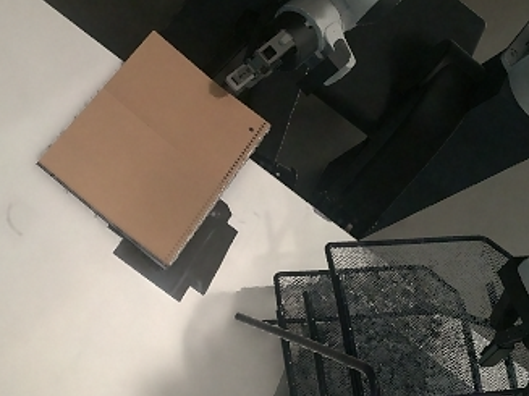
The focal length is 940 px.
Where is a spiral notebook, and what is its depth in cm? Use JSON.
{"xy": [177, 130], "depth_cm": 120.8}
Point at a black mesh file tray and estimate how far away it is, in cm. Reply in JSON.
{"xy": [314, 345], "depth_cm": 99.1}
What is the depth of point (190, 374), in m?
1.11
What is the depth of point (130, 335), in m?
1.10
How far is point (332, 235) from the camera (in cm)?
125.7
